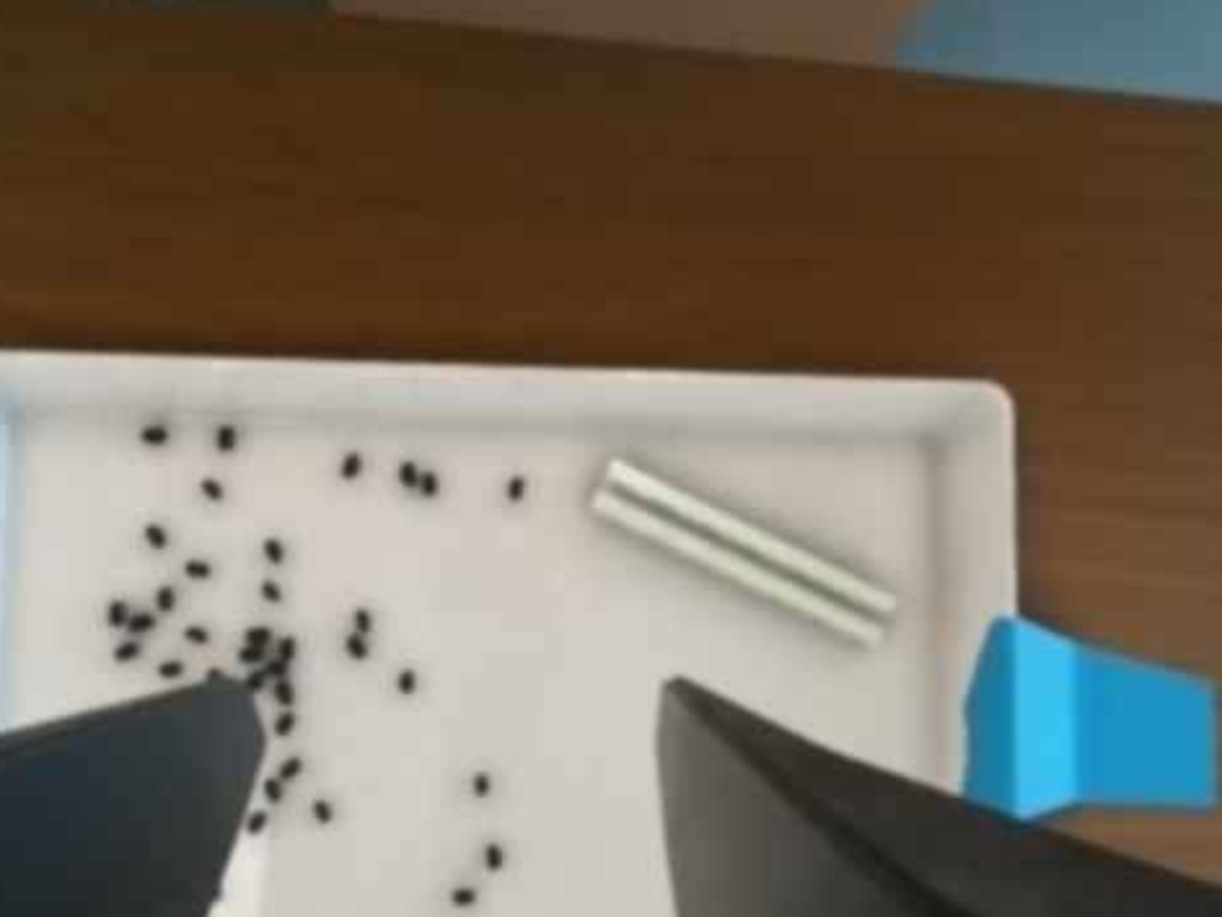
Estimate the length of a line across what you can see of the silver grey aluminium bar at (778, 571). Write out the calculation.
Physical size: about 12.1 cm
Edge pixels: (600, 484), (880, 622)
Size in the image = sqrt((880 - 600)^2 + (622 - 484)^2) = 312 px
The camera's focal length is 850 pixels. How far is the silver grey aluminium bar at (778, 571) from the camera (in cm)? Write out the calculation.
Depth = focal length * physical size / size in the image = 850 * 12.1 / 312 = 33.0 cm
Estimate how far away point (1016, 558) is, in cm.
35.3
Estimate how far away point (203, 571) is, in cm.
32.6
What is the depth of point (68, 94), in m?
0.339
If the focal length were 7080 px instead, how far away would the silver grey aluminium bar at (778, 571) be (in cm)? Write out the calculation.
Depth = focal length * physical size / size in the image = 7080 * 12.1 / 312 = 274.6 cm
